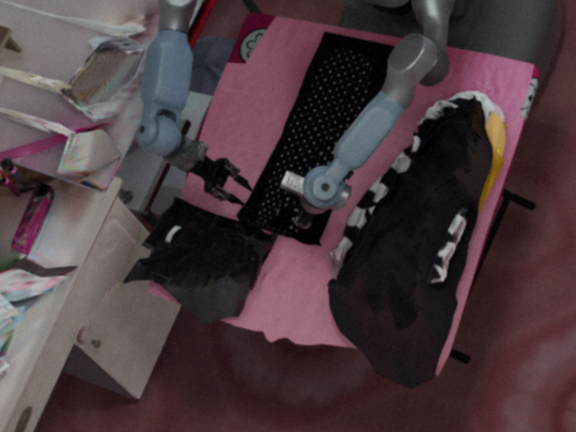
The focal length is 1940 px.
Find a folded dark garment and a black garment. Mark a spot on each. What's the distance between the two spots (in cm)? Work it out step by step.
Folded dark garment: pixel (196, 250), depth: about 471.3 cm
Black garment: pixel (391, 266), depth: about 446.4 cm
Offset across the image: about 45.3 cm
Depth offset = 471.3 - 446.4 = 24.9 cm
Distance = sqrt(offset across the image^2 + depth offset^2) = sqrt(45.3^2 + 24.9^2) = 51.7 cm
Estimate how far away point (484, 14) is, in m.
5.12
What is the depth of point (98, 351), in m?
4.94
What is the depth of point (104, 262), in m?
4.86
